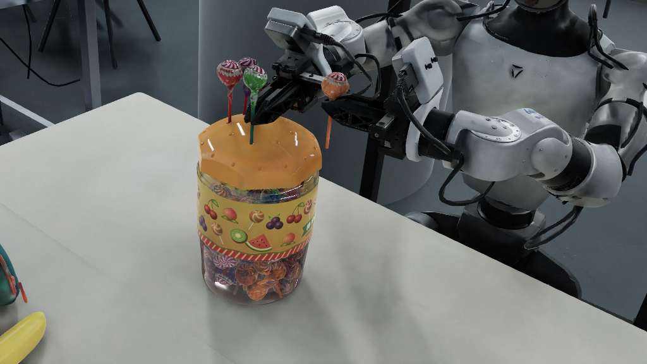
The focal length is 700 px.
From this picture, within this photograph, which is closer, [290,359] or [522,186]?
[290,359]

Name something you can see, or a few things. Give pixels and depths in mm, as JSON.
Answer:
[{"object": "green lollipop", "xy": [251, 75], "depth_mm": 754}, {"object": "orange lollipop", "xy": [332, 86], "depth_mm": 726}]

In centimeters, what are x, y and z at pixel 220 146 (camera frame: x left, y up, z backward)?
(11.8, 4.1, -79.7)

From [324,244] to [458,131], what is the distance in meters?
0.39

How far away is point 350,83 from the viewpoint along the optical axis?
230.5cm

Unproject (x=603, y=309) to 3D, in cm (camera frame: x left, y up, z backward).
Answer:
(-80.7, -36.9, -201.8)

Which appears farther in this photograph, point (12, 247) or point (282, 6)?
point (282, 6)

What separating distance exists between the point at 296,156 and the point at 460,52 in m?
0.34

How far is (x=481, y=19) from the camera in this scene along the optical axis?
3.255ft

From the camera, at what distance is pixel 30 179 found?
3.553 feet

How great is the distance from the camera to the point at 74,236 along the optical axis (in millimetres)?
974

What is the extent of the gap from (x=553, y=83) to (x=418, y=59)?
342 mm

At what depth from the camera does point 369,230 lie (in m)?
1.06

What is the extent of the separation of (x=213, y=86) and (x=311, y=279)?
5.566 feet

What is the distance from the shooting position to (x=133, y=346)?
0.81 meters

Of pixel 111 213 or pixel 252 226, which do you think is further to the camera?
pixel 111 213

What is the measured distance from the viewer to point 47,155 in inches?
45.29

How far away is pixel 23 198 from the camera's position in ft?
3.41
